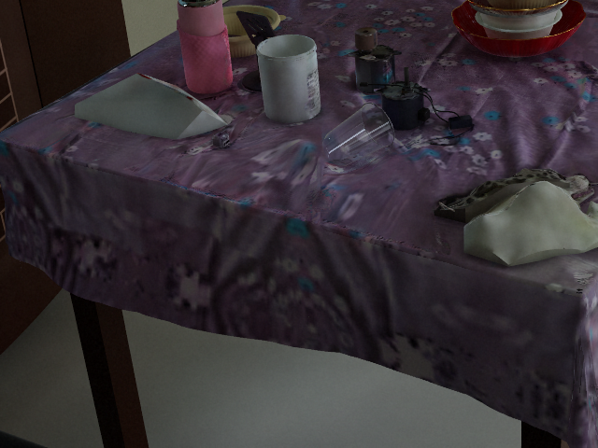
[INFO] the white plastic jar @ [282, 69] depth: 1.78 m.
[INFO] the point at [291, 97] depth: 1.80 m.
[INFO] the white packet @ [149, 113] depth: 1.84 m.
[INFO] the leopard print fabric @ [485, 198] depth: 1.53 m.
